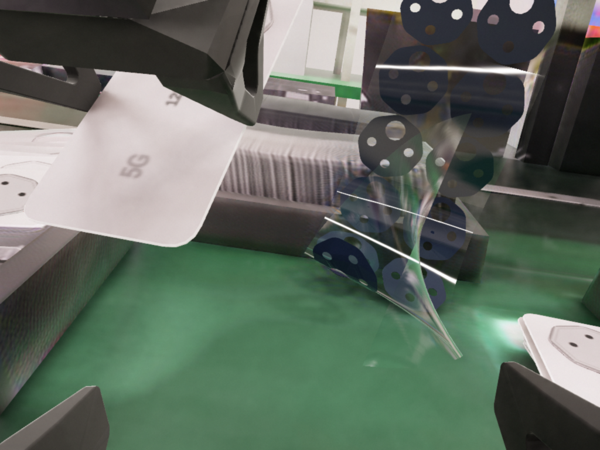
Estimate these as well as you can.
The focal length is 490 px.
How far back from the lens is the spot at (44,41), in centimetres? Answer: 13.0
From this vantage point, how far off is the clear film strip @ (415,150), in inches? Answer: 9.9
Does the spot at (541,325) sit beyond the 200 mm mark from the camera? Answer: yes
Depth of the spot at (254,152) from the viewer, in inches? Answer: 17.0
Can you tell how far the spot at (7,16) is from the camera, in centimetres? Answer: 12.2
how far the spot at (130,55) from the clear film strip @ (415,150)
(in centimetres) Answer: 16.1
